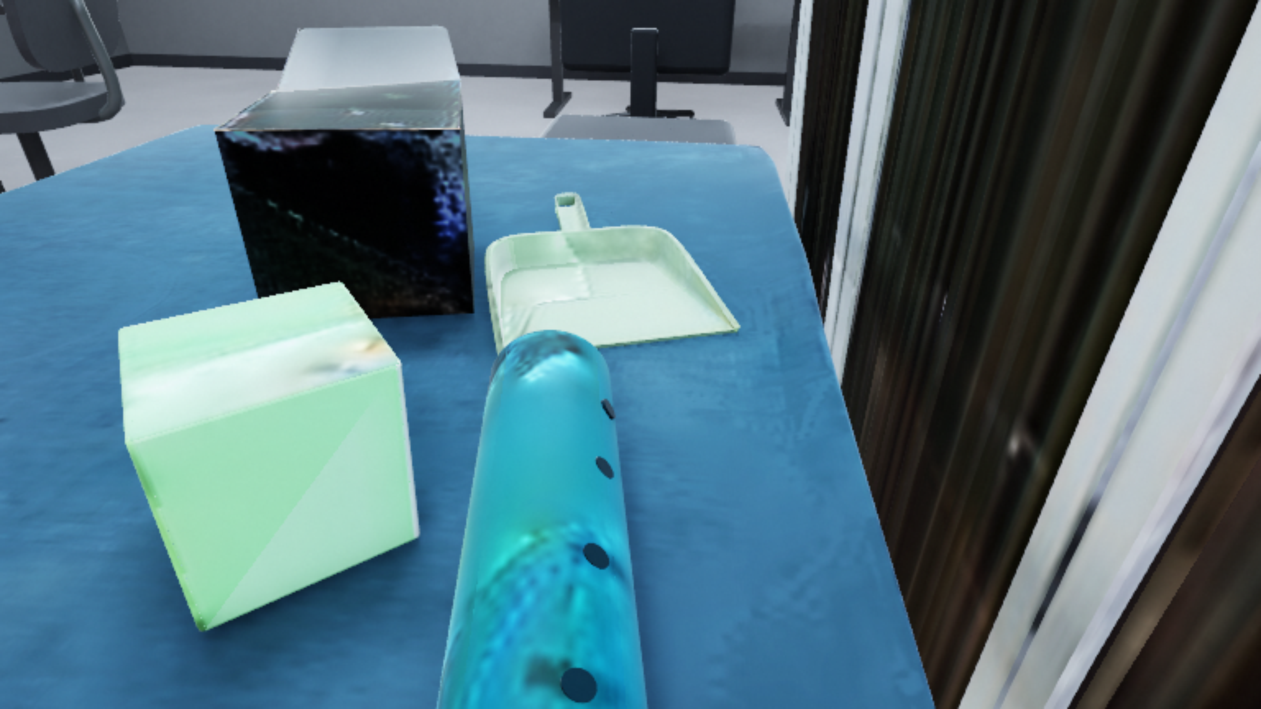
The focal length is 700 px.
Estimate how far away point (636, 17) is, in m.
1.576
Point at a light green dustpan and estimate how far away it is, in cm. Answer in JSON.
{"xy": [659, 299], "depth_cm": 38.9}
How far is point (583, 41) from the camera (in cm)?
161.1
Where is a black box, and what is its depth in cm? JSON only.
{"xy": [370, 158], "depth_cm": 32.5}
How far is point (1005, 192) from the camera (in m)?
0.374
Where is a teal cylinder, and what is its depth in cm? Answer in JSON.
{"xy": [532, 631], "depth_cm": 14.9}
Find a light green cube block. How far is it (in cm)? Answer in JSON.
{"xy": [253, 486], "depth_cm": 19.0}
